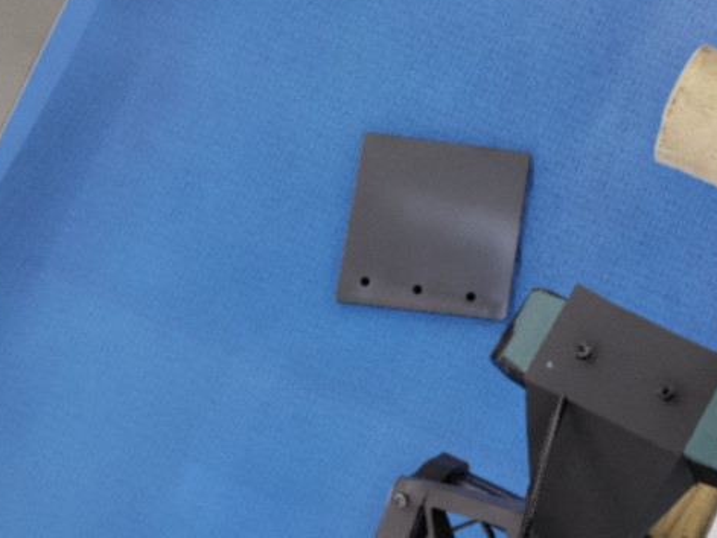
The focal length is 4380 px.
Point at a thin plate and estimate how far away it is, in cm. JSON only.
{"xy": [430, 238], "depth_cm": 158.5}
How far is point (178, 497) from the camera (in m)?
1.564
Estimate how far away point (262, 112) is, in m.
1.602
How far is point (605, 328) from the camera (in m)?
1.314
